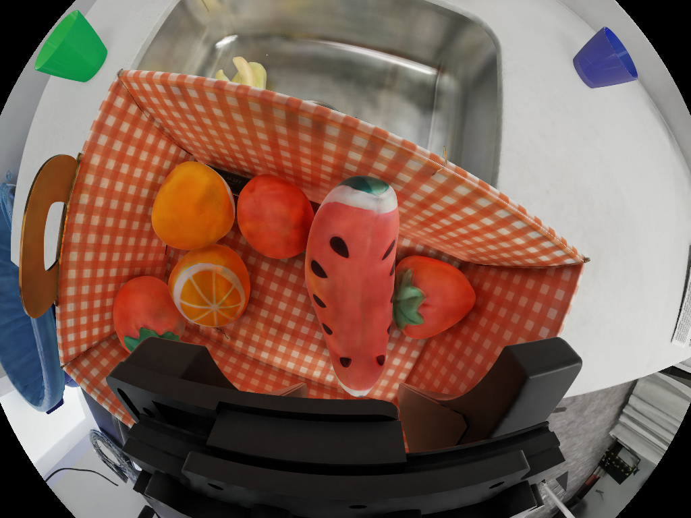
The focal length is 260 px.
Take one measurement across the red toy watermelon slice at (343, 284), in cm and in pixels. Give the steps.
Physical span: about 4.9 cm
Opposite edges: (305, 281), (393, 288)
Span in pixels = sqrt((393 - 305)^2 + (288 - 281)^2) = 88 px
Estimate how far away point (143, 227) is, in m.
0.13
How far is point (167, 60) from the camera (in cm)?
20.1
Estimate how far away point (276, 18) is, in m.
0.24
